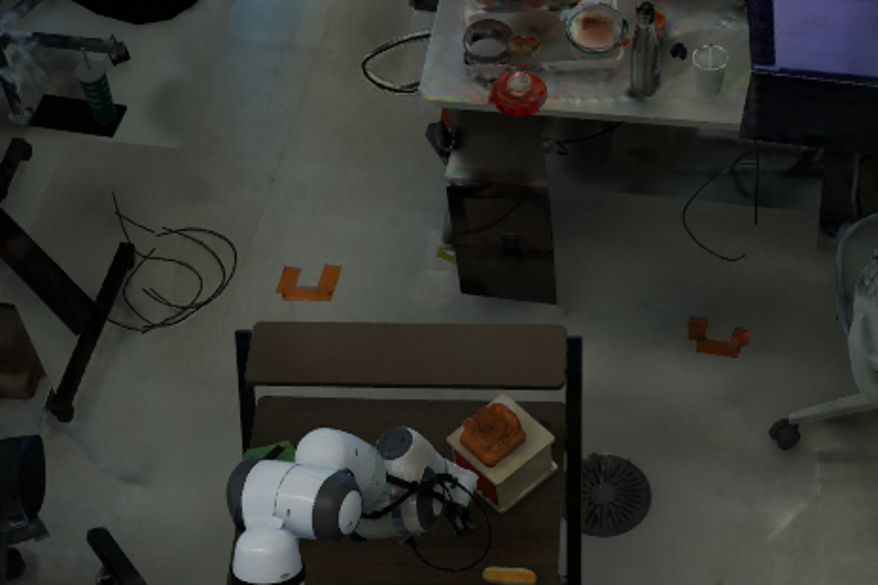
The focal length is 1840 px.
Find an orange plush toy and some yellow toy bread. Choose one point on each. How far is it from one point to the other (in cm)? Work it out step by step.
Orange plush toy: pixel (485, 440), depth: about 344.0 cm
Yellow toy bread: pixel (521, 578), depth: about 343.0 cm
Gap across the image: about 26.5 cm
Depth gap = 344.0 - 343.0 = 1.0 cm
Distance = sqrt(gap across the image^2 + depth gap^2) = sqrt(26.5^2 + 1.0^2) = 26.5 cm
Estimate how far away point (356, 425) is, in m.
3.684
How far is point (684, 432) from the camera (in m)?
4.447
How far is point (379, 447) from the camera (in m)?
3.179
